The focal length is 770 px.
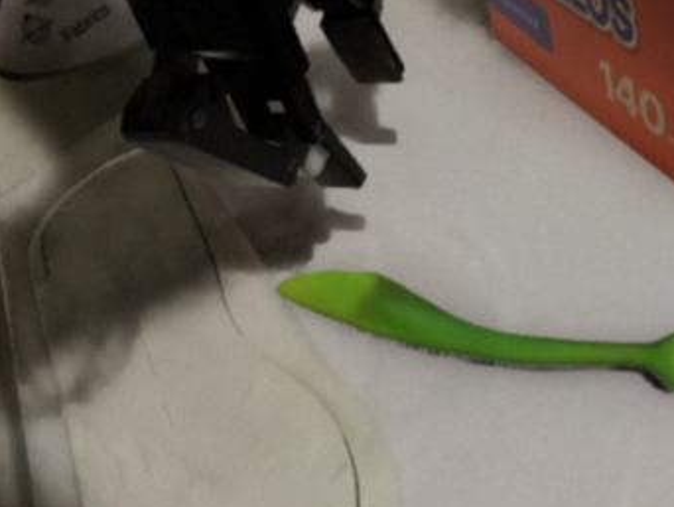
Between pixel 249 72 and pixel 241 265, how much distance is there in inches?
5.34

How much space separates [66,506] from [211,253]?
0.140 meters

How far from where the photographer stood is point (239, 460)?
301 mm

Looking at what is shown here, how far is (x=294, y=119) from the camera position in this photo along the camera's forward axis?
26.3 cm

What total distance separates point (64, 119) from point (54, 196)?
2.21 inches

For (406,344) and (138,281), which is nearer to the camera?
(406,344)

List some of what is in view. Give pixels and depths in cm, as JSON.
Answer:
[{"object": "dispenser lid", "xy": [136, 354], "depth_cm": 35.6}]

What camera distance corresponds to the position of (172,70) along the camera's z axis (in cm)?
22.3

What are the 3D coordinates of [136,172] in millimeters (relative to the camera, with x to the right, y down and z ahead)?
(-119, -48, 447)

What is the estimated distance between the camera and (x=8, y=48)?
47.8cm

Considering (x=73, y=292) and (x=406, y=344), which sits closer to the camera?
(x=406, y=344)

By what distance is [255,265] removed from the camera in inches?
14.68

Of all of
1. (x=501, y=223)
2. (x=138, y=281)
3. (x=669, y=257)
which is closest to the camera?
(x=669, y=257)

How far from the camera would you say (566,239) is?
32.2 centimetres

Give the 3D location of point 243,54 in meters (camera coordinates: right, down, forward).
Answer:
(-0.030, -0.062, 0.245)

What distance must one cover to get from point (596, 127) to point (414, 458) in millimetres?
167

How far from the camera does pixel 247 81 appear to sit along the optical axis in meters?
0.259

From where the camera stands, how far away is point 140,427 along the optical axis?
0.329m
